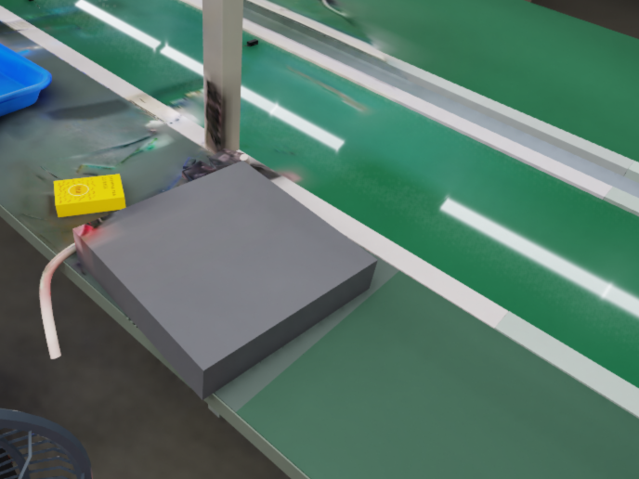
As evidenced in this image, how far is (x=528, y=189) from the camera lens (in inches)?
37.77

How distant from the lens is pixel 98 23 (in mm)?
1256

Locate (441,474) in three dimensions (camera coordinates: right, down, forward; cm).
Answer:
(11.7, 22.5, 55.7)

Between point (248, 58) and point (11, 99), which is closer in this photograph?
point (11, 99)

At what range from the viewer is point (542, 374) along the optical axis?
2.179ft

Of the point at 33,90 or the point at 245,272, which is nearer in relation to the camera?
the point at 245,272

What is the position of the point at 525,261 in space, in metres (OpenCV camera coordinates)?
(0.289, 0.031, 0.819)

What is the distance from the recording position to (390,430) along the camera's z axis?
587 mm

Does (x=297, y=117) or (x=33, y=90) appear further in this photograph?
(x=297, y=117)

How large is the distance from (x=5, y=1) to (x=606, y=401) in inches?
55.02

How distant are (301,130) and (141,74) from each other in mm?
342

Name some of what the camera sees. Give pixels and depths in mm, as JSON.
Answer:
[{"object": "yellow box", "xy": [84, 190], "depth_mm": 781}, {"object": "standing floor fan", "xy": [69, 446], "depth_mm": 468}, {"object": "grey box", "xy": [254, 279], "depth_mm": 653}]

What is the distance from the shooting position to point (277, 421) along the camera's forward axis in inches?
22.78

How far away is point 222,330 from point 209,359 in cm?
3.8

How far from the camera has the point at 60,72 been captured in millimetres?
1064

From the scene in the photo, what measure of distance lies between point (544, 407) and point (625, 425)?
86mm

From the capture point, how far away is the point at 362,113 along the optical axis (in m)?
1.090

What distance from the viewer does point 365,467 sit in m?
0.553
